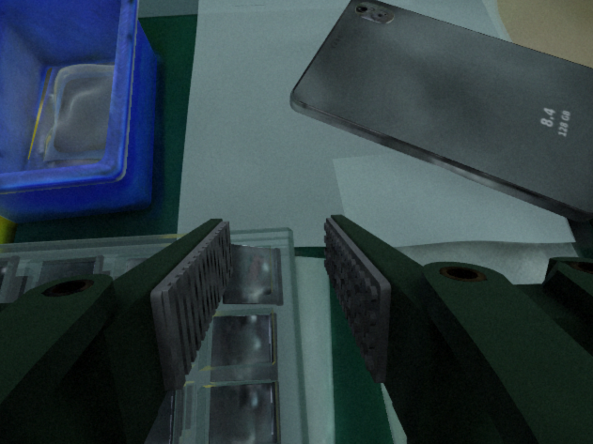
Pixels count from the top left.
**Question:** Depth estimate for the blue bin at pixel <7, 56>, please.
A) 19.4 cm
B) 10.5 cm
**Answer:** A

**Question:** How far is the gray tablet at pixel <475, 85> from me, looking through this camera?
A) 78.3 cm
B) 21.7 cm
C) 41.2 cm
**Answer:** B

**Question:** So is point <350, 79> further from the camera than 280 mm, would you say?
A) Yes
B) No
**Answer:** B

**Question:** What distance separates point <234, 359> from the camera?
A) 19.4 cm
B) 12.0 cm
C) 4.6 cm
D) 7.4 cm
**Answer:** B

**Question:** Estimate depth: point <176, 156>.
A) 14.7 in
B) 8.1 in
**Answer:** B

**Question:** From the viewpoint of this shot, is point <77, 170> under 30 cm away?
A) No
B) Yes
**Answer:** B

